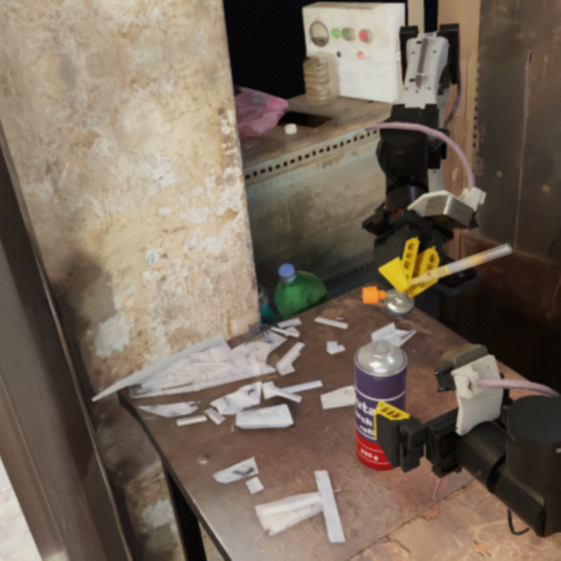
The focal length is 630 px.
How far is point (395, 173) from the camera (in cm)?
81.7
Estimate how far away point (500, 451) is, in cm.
60.8
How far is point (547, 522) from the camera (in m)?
0.563
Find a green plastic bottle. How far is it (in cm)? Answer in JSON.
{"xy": [288, 293], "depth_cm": 114.9}
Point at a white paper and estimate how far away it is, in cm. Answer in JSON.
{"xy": [269, 417], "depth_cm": 90.7}
